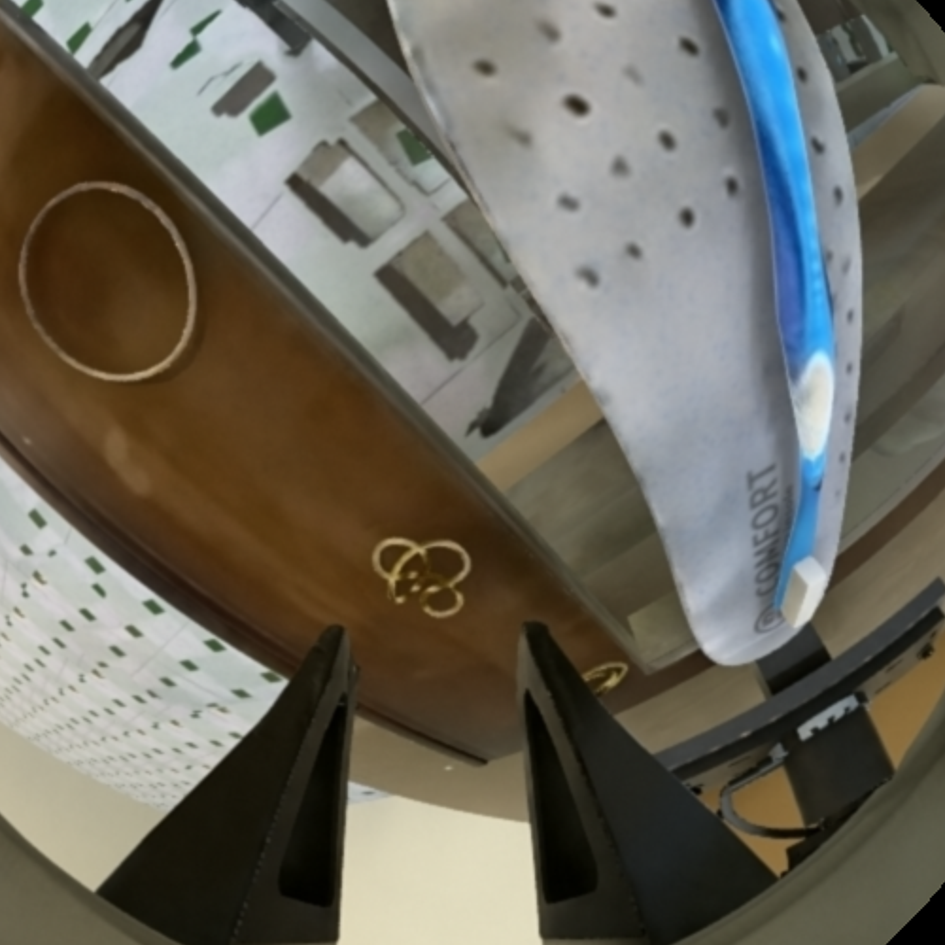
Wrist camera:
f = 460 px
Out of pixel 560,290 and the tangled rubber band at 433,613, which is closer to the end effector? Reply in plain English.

Looks like the tangled rubber band at 433,613.

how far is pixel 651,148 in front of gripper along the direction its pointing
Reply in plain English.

Pixel 651,148: 1.3 centimetres.

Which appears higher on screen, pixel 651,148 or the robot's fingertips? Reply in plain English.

In the photo, pixel 651,148 appears higher than the robot's fingertips.

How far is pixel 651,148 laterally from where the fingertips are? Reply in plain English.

Approximately 3.4 centimetres to the right.

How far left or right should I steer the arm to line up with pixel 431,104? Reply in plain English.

About 0.1 centimetres to the left.

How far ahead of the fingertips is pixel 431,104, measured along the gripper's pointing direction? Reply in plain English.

1.3 centimetres or so.

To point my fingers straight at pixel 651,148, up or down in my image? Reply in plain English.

Direction: up.

